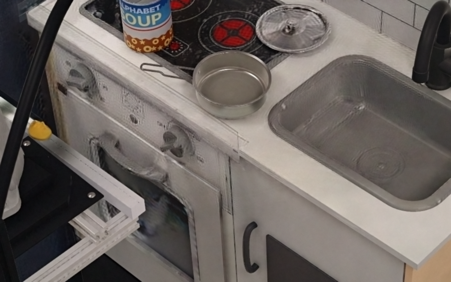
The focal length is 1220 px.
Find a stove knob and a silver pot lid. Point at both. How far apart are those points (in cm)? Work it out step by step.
Stove knob: at (80, 80), depth ≈ 162.5 cm
Silver pot lid: at (314, 29), depth ≈ 158.2 cm
Difference across the image ≈ 31.4 cm
Depth difference = 162.5 - 158.2 = 4.3 cm
Total distance = √(difference across the image² + depth difference²) = √(31.4² + 4.3²) = 31.7 cm
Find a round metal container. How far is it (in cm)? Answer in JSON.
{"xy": [216, 76], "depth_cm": 152.4}
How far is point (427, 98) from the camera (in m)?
1.490
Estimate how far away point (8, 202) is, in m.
1.338
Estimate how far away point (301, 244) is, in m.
1.476
